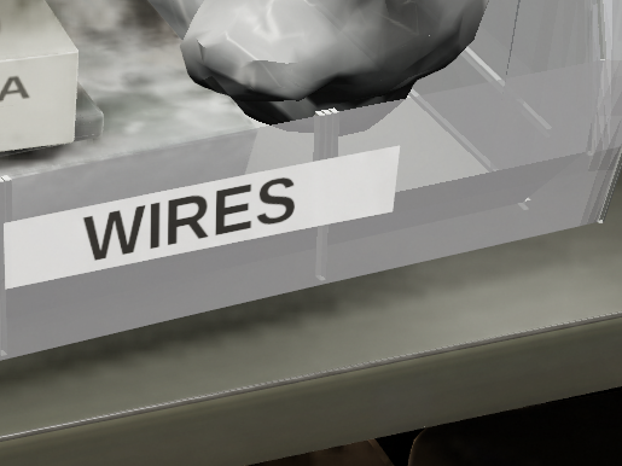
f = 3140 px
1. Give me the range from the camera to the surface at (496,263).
85.7 cm
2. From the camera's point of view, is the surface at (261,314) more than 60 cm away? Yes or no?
yes
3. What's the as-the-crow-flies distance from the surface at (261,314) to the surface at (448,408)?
5.6 cm
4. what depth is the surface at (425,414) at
83.0 cm
